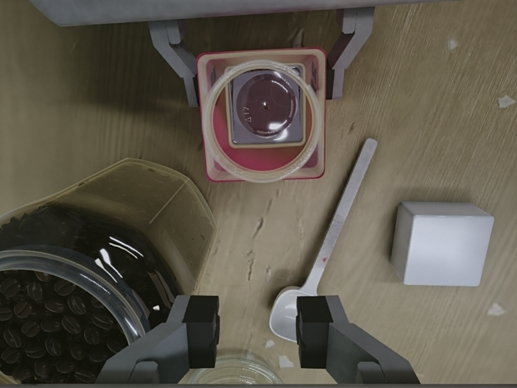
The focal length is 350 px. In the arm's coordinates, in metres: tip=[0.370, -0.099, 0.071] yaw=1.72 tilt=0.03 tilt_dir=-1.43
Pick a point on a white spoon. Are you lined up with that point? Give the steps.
White spoon: pixel (287, 313)
Going straight down, the gripper lands at: (264, 190)
Offset right in the picture ~ 0.020 m
Offset up in the picture ~ -0.109 m
Picture right, in the arm's axes = (cos(yaw), sin(yaw)) = (cos(1.72), sin(1.72)) = (-0.149, 0.989)
Picture up, in the arm's axes = (-sin(yaw), cos(yaw)) = (-0.989, -0.149)
Move = offset right * picture right + offset up * picture up = 0.020 * (-0.149, 0.989) + (-0.109) * (-0.989, -0.149) = (0.105, 0.036) m
Target = tip + move = (0.370, -0.099) + (0.105, 0.036) = (0.475, -0.063) m
Distance to move = sqrt(0.105**2 + 0.036**2) = 0.111 m
Lined up (within 0.02 m)? 0.111 >= 0.02, so no
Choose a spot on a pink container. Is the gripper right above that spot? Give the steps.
Pink container: pixel (245, 131)
Going straight down, the gripper lands at: (264, 190)
Offset right in the picture ~ -0.014 m
Offset up in the picture ~ 0.046 m
Picture right, in the arm's axes = (cos(yaw), sin(yaw)) = (cos(1.72), sin(1.72)) = (-0.149, 0.989)
Picture up, in the arm's axes = (-sin(yaw), cos(yaw)) = (-0.989, -0.149)
Move = offset right * picture right + offset up * picture up = -0.014 * (-0.149, 0.989) + 0.046 * (-0.989, -0.149) = (-0.043, -0.021) m
Target = tip + move = (0.370, -0.099) + (-0.043, -0.021) = (0.327, -0.120) m
Distance to move = sqrt((-0.043)**2 + (-0.021)**2) = 0.048 m
Lined up (within 0.02 m)? 0.048 >= 0.02, so no
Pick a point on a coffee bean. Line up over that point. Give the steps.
Coffee bean: pixel (48, 323)
Going straight down, the gripper lands at: (264, 190)
Offset right in the picture ~ -0.096 m
Offset up in the picture ~ -0.025 m
Picture right, in the arm's axes = (cos(yaw), sin(yaw)) = (cos(1.72), sin(1.72)) = (-0.149, 0.989)
Picture up, in the arm's axes = (-sin(yaw), cos(yaw)) = (-0.989, -0.149)
Move = offset right * picture right + offset up * picture up = -0.096 * (-0.149, 0.989) + (-0.025) * (-0.989, -0.149) = (0.039, -0.091) m
Target = tip + move = (0.370, -0.099) + (0.039, -0.091) = (0.409, -0.190) m
Distance to move = sqrt(0.039**2 + (-0.091)**2) = 0.099 m
Lined up to begin with (within 0.02 m)? 0.099 >= 0.02, so no
